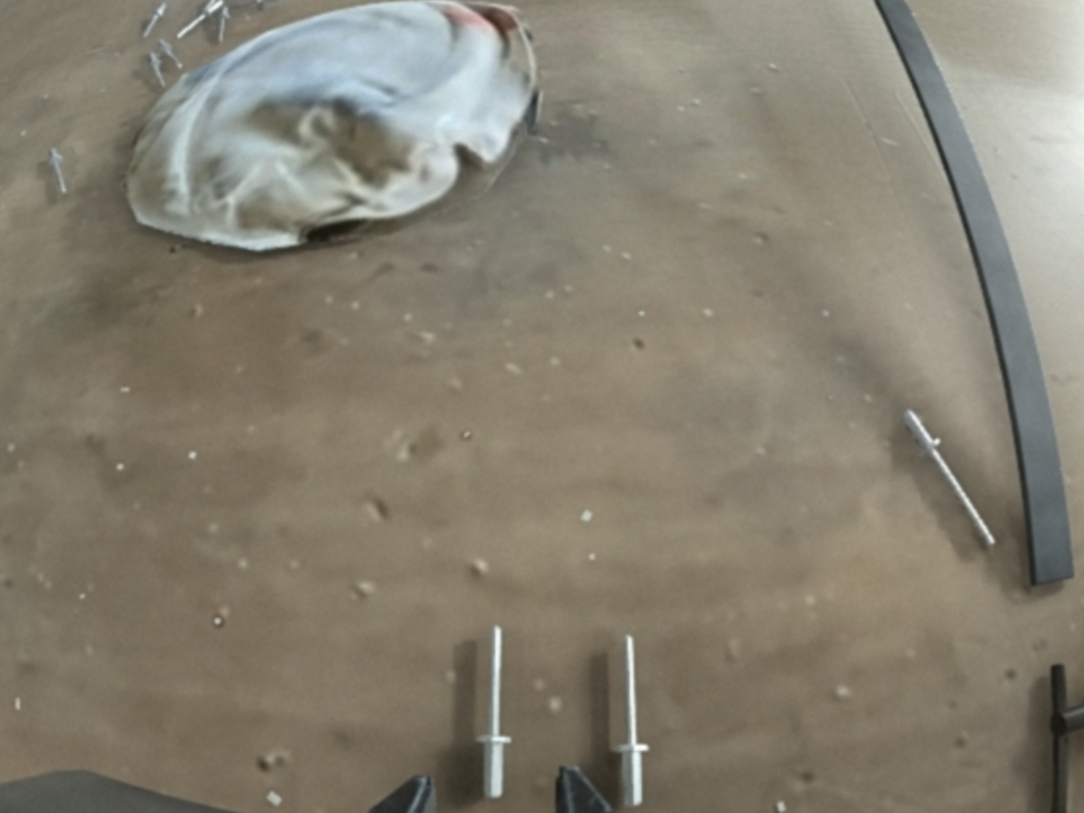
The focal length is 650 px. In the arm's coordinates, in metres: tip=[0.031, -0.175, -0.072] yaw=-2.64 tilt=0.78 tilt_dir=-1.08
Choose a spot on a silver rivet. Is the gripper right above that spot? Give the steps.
Silver rivet: pixel (494, 763)
Where the gripper would land: (498, 778)
Offset right in the picture ≈ 0.000 m
Offset up in the picture ≈ 0.004 m
Picture right, in the arm's axes = (cos(yaw), sin(yaw)) = (cos(-2.64), sin(-2.64)) = (-0.877, -0.481)
Picture up, in the arm's axes = (-sin(yaw), cos(yaw)) = (0.481, -0.877)
Move = offset right × picture right + offset up × picture up = 0.000 × (-0.877, -0.481) + 0.004 × (0.481, -0.877) = (0.002, -0.004) m
Goal = tip + move = (0.031, -0.175) + (0.002, -0.004) = (0.033, -0.179) m
Distance to move = √(0.002² + (-0.004)²) = 0.004 m
Lined up (within 0.02 m)? 0.004 < 0.02, so yes
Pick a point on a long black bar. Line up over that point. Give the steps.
Long black bar: pixel (1016, 375)
Where the gripper would land: (498, 778)
Offset right in the picture ≈ 0.157 m
Offset up in the picture ≈ 0.093 m
Picture right, in the arm's axes = (cos(yaw), sin(yaw)) = (cos(-2.64), sin(-2.64)) = (-0.877, -0.481)
Picture up, in the arm's axes = (-sin(yaw), cos(yaw)) = (0.481, -0.877)
Move = offset right × picture right + offset up × picture up = 0.157 × (-0.877, -0.481) + 0.093 × (0.481, -0.877) = (-0.093, -0.157) m
Goal = tip + move = (0.031, -0.175) + (-0.093, -0.157) = (-0.062, -0.332) m
Distance to move = √((-0.093)² + (-0.157)²) = 0.182 m
Lined up to begin with (within 0.02 m)? 0.182 ≥ 0.02, so no
